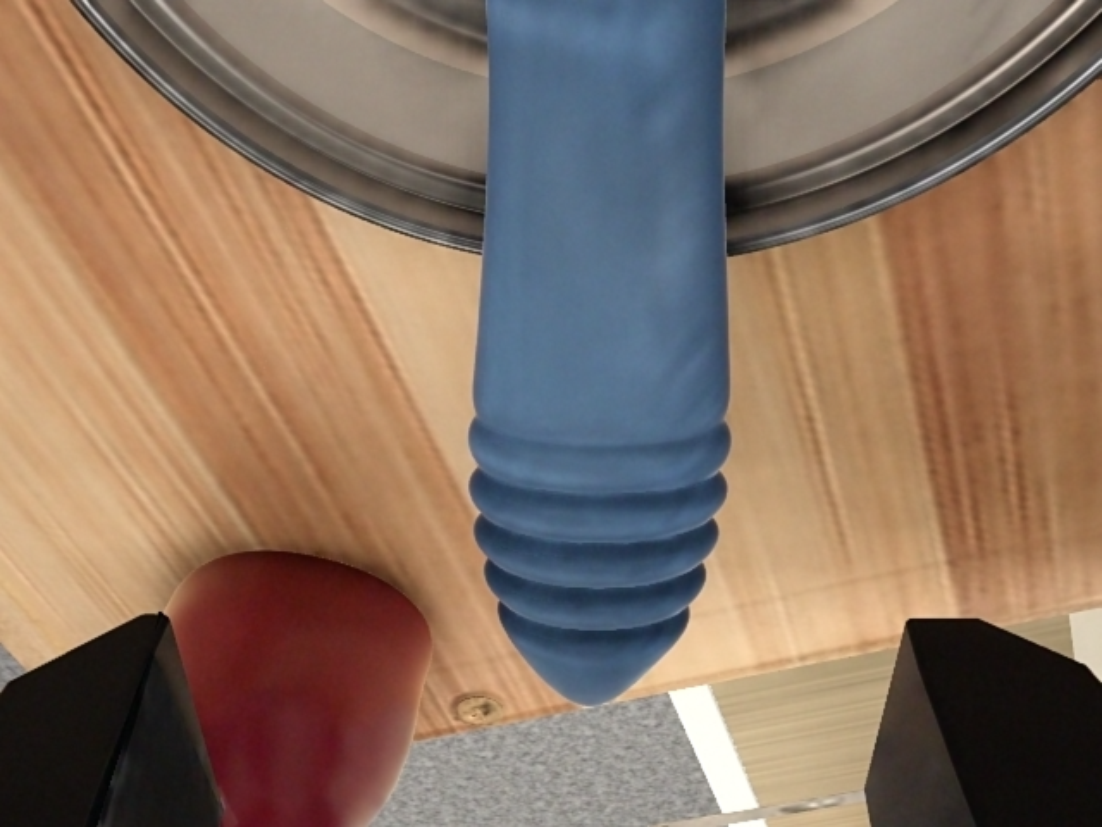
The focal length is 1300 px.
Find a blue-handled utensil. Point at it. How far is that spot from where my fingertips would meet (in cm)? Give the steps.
Where the fingertips would meet: at (542, 723), depth ≈ 10.0 cm
Blue-handled utensil: at (596, 224), depth ≈ 9.9 cm
Forward = object depth - fingertip depth = 9.9 - 10.0 = -0.1 cm
Right of the fingertips ≈ 0.4 cm
Down from the fingertips ≈ -3.8 cm
Total distance = sqrt(forward^2 + right^2 + down^2) = sqrt((-0.1)^2 + 0.4^2 + (-3.8)^2) = 3.8 cm
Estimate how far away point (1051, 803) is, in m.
0.078
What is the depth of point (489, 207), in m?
0.103
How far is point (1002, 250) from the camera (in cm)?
14.9
